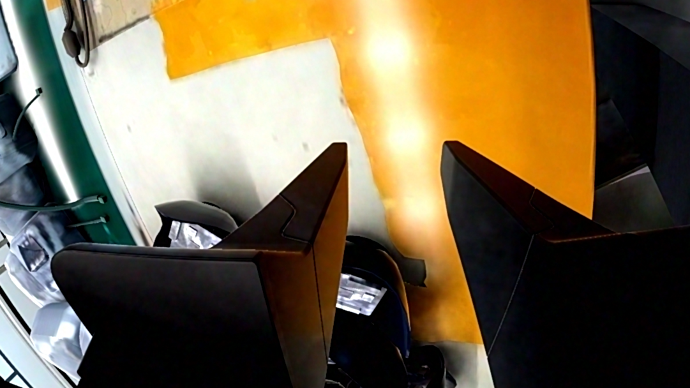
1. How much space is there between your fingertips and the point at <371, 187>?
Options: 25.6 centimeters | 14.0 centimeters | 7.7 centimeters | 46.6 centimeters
14.0 centimeters
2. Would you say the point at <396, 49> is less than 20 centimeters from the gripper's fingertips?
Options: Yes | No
Yes
